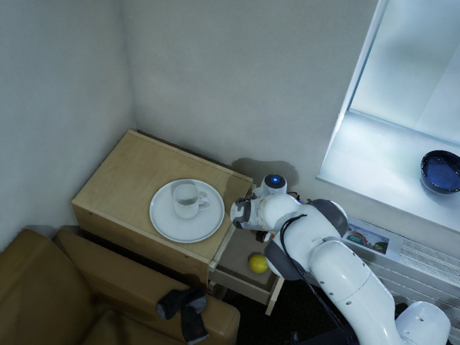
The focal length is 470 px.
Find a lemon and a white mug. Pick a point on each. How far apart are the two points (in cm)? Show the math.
Lemon: at (260, 265), depth ≈ 170.9 cm
White mug: at (186, 210), depth ≈ 160.0 cm
Difference in the image plane ≈ 33.1 cm
Depth difference = 170.9 - 160.0 = 10.9 cm
Distance = √(difference in the image plane² + depth difference²) = √(33.1² + 10.9²) = 34.8 cm
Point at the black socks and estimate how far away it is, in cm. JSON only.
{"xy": [190, 318], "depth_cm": 148.3}
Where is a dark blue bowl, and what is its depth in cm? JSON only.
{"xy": [436, 166], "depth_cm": 181.2}
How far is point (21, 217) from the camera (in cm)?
149.2
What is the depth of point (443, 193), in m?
1.71
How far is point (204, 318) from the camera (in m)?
1.49
